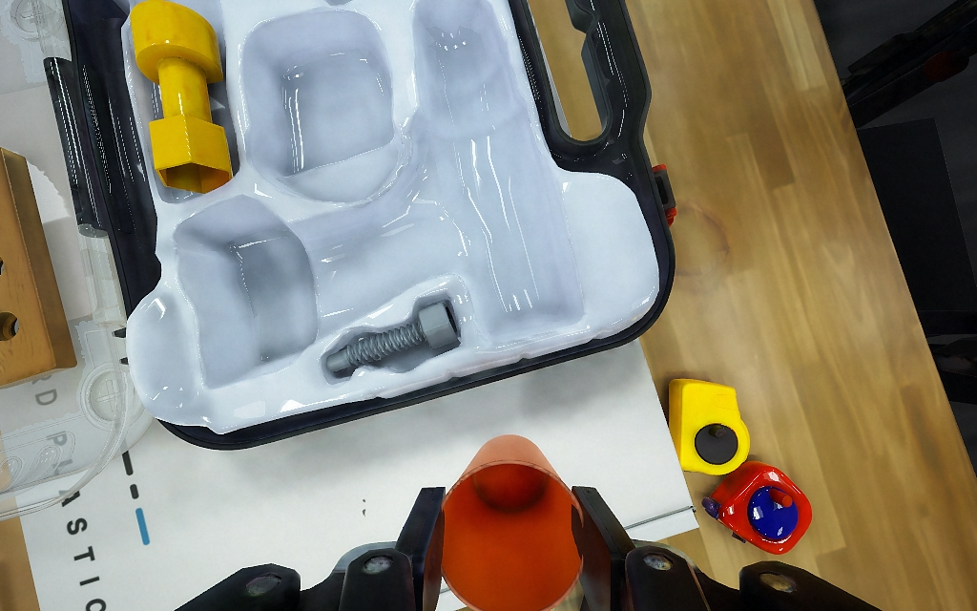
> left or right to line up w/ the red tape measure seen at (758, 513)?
right
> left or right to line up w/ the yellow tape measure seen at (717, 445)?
right
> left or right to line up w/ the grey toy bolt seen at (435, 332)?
left
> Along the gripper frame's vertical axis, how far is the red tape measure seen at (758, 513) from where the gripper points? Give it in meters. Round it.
down by 0.08 meters
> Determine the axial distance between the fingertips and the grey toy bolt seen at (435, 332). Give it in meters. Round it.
approximately 0.03 meters
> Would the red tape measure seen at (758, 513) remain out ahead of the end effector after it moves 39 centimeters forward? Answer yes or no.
no
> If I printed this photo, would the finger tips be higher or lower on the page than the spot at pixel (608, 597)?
higher
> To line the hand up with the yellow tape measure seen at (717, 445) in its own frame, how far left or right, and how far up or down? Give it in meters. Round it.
right by 0.16 meters, down by 0.03 meters
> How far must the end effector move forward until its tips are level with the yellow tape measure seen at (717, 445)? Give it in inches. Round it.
approximately 7 inches
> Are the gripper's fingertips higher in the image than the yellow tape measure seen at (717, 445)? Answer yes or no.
no
